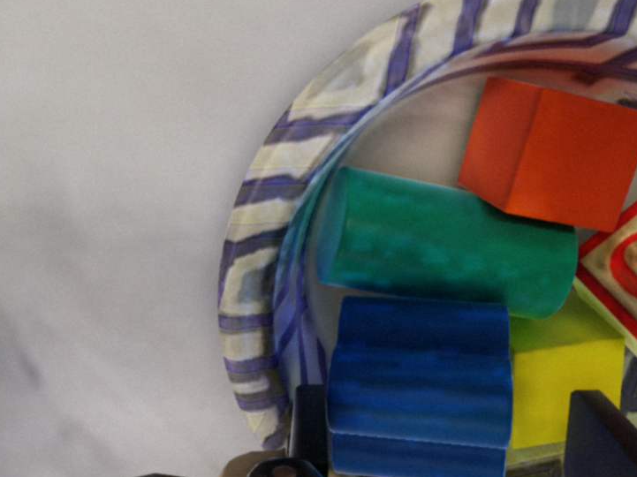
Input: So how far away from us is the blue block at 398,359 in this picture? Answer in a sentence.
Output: I'd say 163 mm.
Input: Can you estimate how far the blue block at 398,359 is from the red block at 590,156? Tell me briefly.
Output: Straight line: 64 mm.
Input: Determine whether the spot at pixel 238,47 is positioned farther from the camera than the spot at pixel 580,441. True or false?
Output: True
